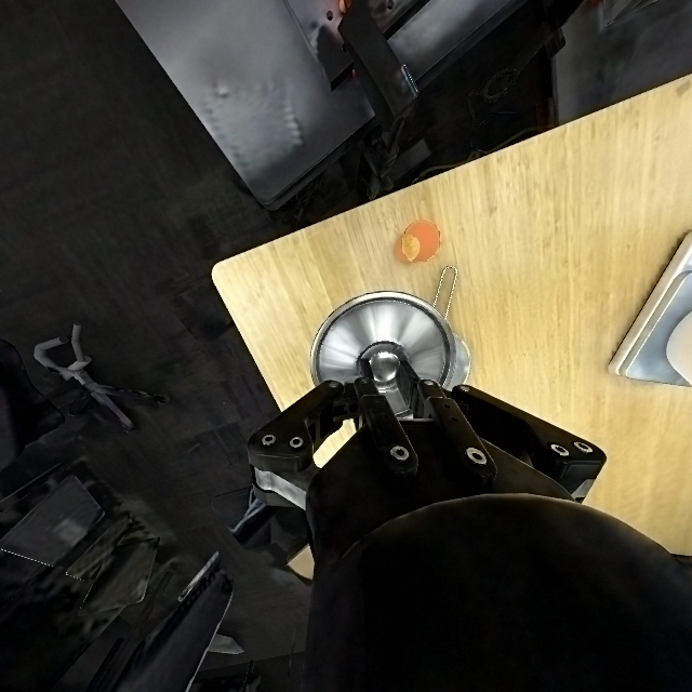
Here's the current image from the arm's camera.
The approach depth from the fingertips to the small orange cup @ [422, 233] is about twelve centimetres.
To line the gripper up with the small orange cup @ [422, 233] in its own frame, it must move twelve centimetres up.
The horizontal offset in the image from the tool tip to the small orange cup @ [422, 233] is six centimetres to the right.
